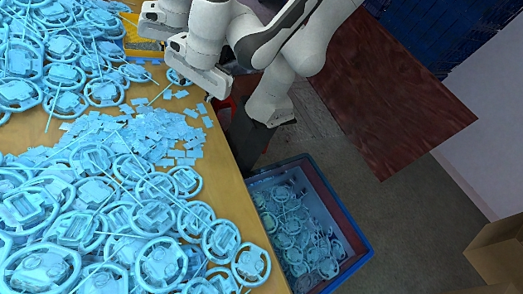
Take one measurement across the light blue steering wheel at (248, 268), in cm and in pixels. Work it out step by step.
Physical size ≈ 10.4 cm
Opposite edges: (232, 271), (270, 264)
Size in pixels = √((270 − 232)² + (271 − 264)²) = 39 px
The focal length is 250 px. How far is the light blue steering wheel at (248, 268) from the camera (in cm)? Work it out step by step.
Distance from the camera = focal length × physical size / size in pixels = 250 × 10.4 / 39 = 66.7 cm
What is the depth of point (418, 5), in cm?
181.3
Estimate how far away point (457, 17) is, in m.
1.622
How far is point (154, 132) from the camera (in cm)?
78.3
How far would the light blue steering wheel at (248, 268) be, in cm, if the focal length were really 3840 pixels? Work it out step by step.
Distance from the camera = focal length × physical size / size in pixels = 3840 × 10.4 / 39 = 1024.0 cm
